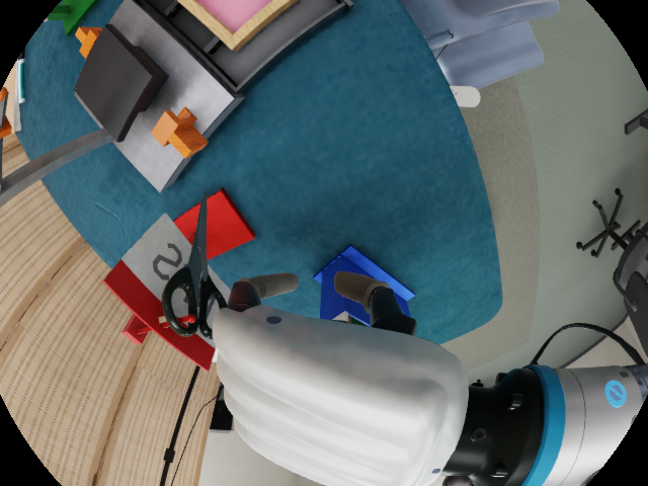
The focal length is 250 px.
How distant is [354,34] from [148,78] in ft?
0.687

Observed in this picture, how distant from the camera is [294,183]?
30.3cm

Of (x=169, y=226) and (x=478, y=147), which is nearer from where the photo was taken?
(x=169, y=226)

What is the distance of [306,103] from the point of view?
24.5 centimetres

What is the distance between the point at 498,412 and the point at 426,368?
0.112ft

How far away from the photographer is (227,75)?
21.3cm

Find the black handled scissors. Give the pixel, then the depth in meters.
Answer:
[195,262], 0.210 meters

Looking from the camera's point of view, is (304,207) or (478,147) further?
(478,147)

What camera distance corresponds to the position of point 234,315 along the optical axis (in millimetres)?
90

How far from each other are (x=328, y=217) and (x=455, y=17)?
1.491 feet

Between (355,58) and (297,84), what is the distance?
0.234 ft

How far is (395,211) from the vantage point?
1.051ft

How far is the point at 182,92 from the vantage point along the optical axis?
0.654ft

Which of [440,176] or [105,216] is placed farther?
[105,216]

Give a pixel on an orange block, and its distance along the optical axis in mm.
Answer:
[182,123], 193 mm

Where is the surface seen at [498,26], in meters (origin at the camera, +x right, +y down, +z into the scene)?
(0.312, -0.386, 0.236)

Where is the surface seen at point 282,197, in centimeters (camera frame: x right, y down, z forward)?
(-5.3, -5.9, 31.5)

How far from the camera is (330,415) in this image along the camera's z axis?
0.062 metres

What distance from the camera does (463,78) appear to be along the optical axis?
496 millimetres
